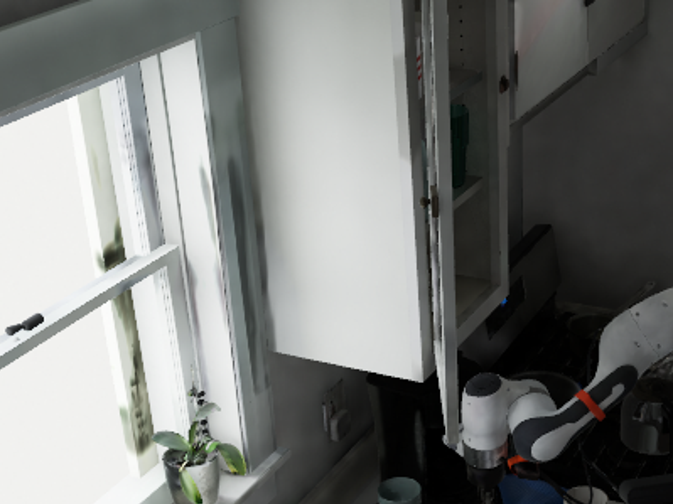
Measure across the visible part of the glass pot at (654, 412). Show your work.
True size: about 17.9 cm
Opposite edges: (649, 454), (659, 376)
Size in pixels = sqrt((659 - 649)^2 + (454 - 376)^2) = 79 px
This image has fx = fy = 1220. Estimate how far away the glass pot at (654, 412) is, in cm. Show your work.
Distance from the camera = focal length * true size / size in pixels = 1220 * 17.9 / 79 = 276.4 cm
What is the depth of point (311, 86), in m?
1.965
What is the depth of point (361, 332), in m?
2.163
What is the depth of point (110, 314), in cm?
212.2
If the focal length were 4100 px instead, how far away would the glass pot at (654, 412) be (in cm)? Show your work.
Distance from the camera = focal length * true size / size in pixels = 4100 * 17.9 / 79 = 929.0 cm
